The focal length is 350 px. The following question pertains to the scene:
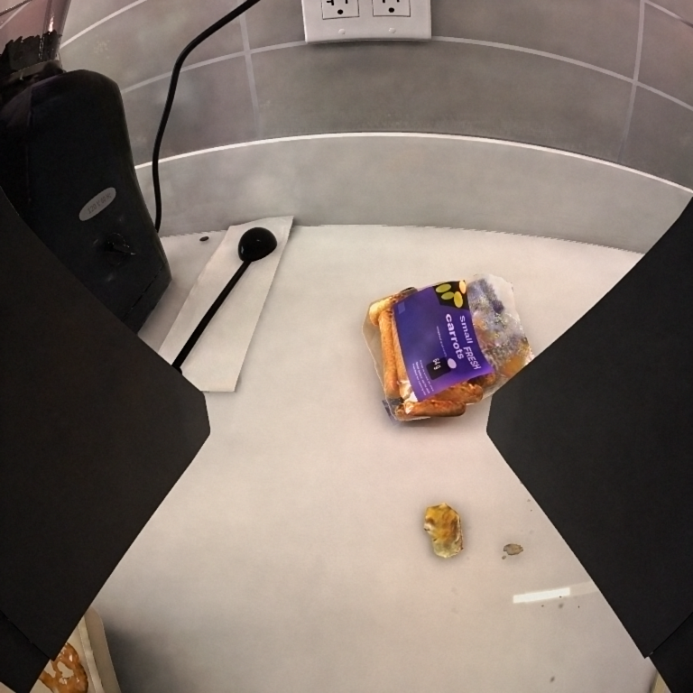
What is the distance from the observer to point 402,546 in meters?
0.15

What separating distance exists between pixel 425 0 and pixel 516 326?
30.0 centimetres

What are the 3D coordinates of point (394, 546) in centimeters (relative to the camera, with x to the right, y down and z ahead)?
(2.4, 9.9, 15.2)

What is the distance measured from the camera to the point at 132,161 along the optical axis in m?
0.23

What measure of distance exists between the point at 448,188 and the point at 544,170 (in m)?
0.11

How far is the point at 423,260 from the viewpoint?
318 millimetres

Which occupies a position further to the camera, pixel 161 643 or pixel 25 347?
pixel 161 643

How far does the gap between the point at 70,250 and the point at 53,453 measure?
0.761ft

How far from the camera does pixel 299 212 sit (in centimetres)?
37.1

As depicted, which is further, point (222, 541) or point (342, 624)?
point (222, 541)

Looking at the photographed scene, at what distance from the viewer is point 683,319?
0.03 m

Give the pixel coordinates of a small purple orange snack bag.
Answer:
[433,368]

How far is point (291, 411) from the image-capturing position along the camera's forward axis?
0.21 m

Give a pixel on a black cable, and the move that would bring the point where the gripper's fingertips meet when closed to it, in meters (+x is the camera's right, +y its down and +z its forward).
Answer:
[163,120], offset (-0.168, -0.224, 0.157)

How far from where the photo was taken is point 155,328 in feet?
0.92

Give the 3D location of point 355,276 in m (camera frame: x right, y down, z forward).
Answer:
(0.008, -0.062, 0.306)

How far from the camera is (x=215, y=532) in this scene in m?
0.16

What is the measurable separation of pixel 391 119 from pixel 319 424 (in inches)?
11.61

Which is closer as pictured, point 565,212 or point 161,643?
point 161,643

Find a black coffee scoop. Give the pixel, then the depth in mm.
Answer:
(257,245), 328 mm
